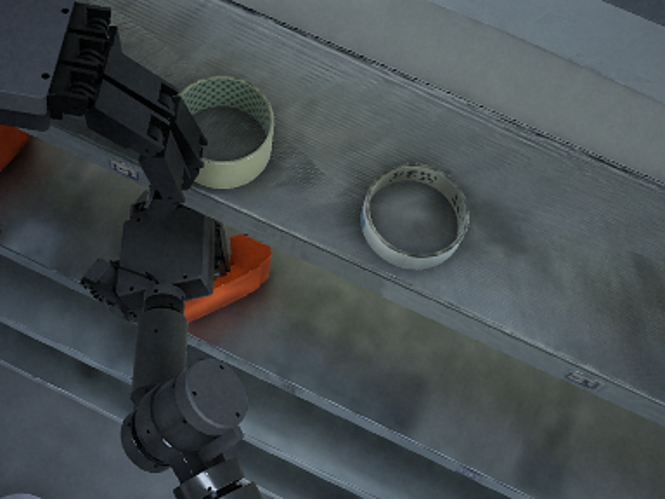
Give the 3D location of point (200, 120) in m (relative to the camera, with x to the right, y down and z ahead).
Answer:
(-0.112, -0.109, 0.766)

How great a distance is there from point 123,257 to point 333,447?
63.1cm

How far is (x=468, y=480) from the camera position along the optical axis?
4.820 feet

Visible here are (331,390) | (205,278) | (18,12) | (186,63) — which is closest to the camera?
(18,12)

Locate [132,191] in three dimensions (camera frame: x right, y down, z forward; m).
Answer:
(-0.259, -0.075, 1.174)

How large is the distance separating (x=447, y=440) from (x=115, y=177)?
53.5cm

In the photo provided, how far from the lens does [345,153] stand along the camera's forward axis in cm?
76.9

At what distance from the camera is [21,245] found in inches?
44.35

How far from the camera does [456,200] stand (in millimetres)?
749

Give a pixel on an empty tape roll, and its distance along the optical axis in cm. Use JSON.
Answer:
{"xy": [208, 87], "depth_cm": 74.4}

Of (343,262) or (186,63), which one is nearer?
(343,262)

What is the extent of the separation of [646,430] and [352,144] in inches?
23.40

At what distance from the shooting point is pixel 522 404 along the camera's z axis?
1120mm

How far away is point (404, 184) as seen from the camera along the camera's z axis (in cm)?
76.3

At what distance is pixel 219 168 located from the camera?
0.71m

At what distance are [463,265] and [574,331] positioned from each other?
0.10 meters

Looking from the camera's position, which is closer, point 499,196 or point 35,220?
point 499,196

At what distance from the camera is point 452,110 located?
0.80 metres
